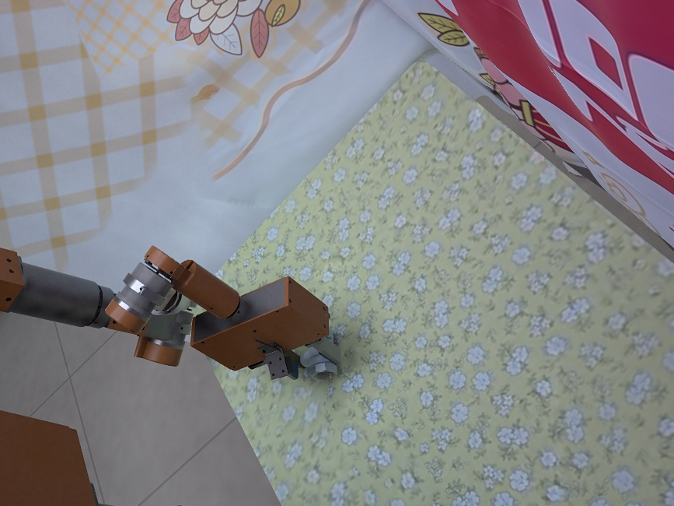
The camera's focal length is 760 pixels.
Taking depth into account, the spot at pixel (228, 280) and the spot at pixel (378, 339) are 0.33 m apart.
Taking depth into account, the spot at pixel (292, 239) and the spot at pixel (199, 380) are 1.16 m apart.
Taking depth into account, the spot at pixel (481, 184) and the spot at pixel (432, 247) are 0.11 m apart.
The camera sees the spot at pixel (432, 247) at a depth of 1.08 m.
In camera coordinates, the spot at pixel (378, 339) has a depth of 1.08 m.
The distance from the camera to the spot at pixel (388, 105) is 1.23 m.
